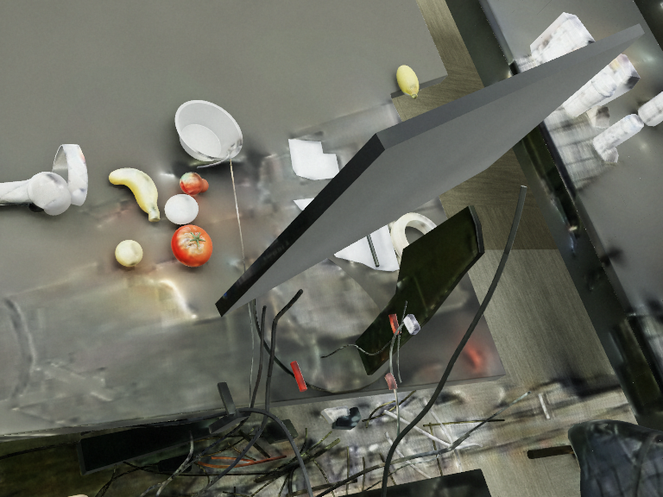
- In terms of distance from the camera, does the point at (400, 28) exceed the red tomato at (187, 248)? Write 1 for yes and 0 for no.
= 1
- how far behind the cable at (440, 384), depth-wise, is the yellow banana at (133, 179) in feet? Leave out the unit.
= 1.0
- Distance from camera: which is greater, the white round toy food at (179, 213) or the point at (615, 243)?
= point at (615, 243)
- Say which is nearer to the lens: the white handled gadget at (53, 198) or the bowl at (206, 140).
= white handled gadget
